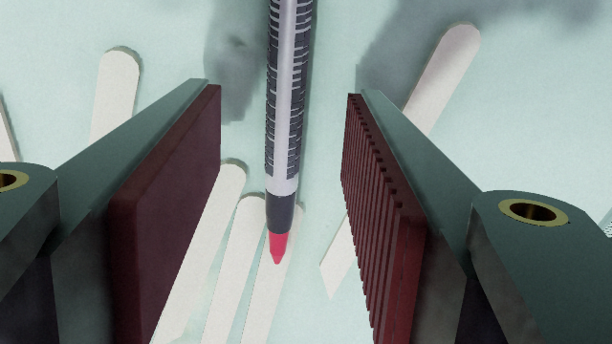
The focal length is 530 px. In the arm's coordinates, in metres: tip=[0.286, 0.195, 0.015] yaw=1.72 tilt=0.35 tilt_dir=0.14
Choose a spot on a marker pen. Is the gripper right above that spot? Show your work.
Marker pen: pixel (284, 153)
Going straight down, the gripper lands at: (283, 121)
Offset right in the picture ≈ 0.000 m
Offset up in the picture ≈ -0.010 m
Picture right, in the arm's axes = (cos(yaw), sin(yaw)) = (cos(1.72), sin(1.72)) = (-0.149, 0.989)
Picture up, in the arm's axes = (-sin(yaw), cos(yaw)) = (-0.989, -0.149)
Move = offset right × picture right + offset up × picture up = 0.000 × (-0.149, 0.989) + (-0.010) × (-0.989, -0.149) = (0.010, 0.001) m
New position = tip + move = (0.286, 0.195) + (0.010, 0.001) = (0.296, 0.196) m
Distance to move = √(0.010² + 0.001²) = 0.010 m
Lined up (within 0.02 m)? 0.010 < 0.02, so yes
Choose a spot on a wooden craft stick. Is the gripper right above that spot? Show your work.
Wooden craft stick: pixel (223, 306)
Going straight down, the gripper lands at: (283, 121)
Offset right in the picture ≈ -0.019 m
Offset up in the picture ≈ -0.088 m
Picture right, in the arm's axes = (cos(yaw), sin(yaw)) = (cos(1.72), sin(1.72)) = (-0.149, 0.989)
Picture up, in the arm's axes = (-sin(yaw), cos(yaw)) = (-0.989, -0.149)
Move = offset right × picture right + offset up × picture up = -0.019 × (-0.149, 0.989) + (-0.088) × (-0.989, -0.149) = (0.090, -0.006) m
New position = tip + move = (0.286, 0.195) + (0.090, -0.006) = (0.376, 0.189) m
Distance to move = √(0.090² + (-0.006)²) = 0.090 m
Lined up (within 0.02 m)? 0.090 ≥ 0.02, so no
